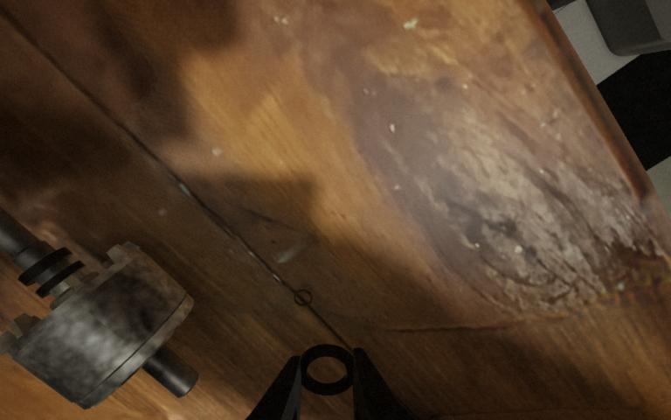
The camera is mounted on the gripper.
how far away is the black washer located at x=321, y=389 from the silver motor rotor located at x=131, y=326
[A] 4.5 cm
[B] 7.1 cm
B
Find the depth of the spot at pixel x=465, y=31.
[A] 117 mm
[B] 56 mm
A
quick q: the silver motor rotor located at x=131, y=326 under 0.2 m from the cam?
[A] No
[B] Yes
B
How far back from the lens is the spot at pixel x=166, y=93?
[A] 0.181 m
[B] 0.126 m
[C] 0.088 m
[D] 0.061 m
B
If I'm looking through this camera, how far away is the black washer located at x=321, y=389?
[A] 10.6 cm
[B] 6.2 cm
A
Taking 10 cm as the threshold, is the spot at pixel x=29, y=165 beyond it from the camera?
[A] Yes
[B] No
A
